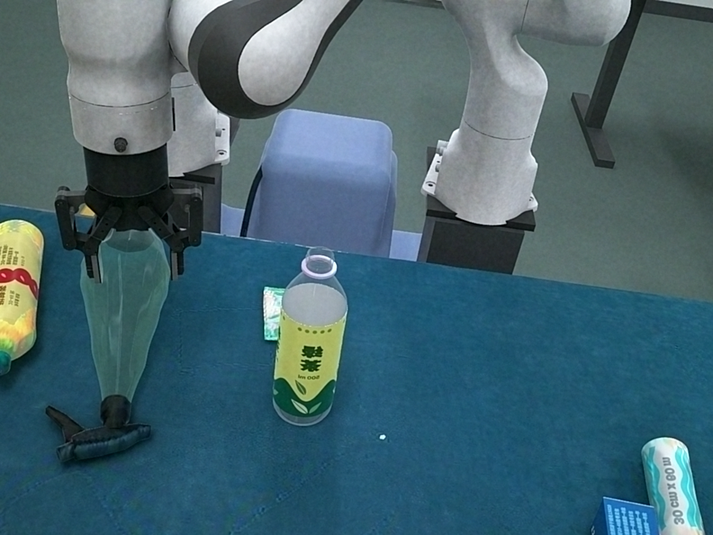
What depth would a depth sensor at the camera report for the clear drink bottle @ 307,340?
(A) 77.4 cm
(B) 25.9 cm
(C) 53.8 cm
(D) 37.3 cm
A
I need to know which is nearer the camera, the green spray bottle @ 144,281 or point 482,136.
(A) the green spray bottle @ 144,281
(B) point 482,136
A
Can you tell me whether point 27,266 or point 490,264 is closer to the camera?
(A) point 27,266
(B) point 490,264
A
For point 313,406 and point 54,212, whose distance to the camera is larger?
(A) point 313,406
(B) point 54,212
B
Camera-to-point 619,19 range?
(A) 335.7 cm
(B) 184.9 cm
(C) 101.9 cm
C
